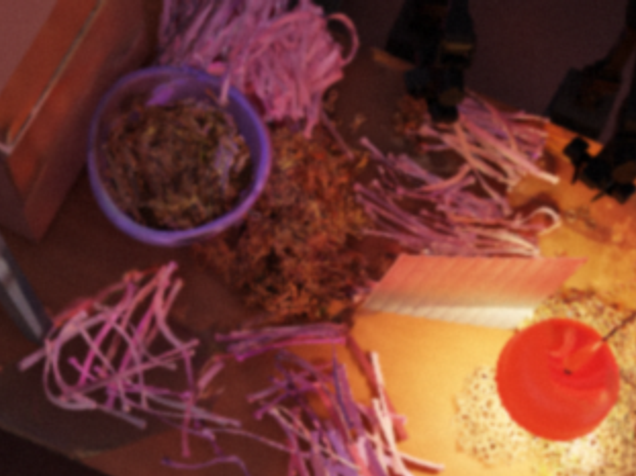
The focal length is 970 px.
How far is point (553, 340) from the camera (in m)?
2.000
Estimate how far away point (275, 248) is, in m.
2.176
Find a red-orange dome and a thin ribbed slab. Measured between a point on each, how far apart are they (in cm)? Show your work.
Red-orange dome: pixel (536, 364), depth ~ 198.0 cm
Thin ribbed slab: pixel (426, 289), depth ~ 202.1 cm
Gap in the image plane ~ 27.5 cm
Depth gap = 202.1 - 198.0 = 4.1 cm
Total distance = sqrt(gap in the image plane**2 + depth gap**2) = sqrt(27.5**2 + 4.1**2) = 27.8 cm
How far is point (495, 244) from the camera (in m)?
2.319
